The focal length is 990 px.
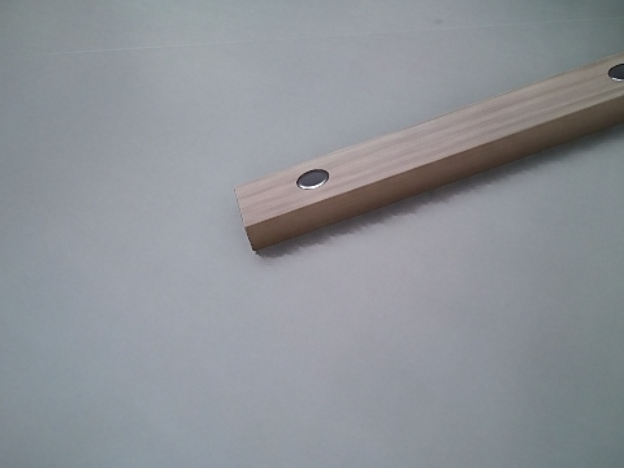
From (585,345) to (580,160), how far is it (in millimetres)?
56

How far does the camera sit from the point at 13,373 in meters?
0.203

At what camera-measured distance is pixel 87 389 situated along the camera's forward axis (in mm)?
193

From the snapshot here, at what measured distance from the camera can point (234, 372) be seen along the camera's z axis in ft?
0.611

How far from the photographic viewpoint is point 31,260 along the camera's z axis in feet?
0.773

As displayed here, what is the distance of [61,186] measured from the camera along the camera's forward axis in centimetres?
26.1

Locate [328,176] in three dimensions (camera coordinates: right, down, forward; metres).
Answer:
(0.004, -0.013, 0.219)

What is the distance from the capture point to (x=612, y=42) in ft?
0.812

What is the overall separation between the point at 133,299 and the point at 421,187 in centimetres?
6.7

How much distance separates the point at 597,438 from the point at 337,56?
0.155 meters

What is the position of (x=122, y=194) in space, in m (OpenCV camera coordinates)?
(-0.048, -0.010, 0.249)

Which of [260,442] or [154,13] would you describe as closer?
[260,442]

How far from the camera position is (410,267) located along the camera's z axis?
198 millimetres

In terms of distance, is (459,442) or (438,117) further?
(438,117)

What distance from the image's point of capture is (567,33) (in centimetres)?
25.7

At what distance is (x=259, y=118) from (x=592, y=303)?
0.115 m

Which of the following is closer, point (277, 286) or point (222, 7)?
point (277, 286)
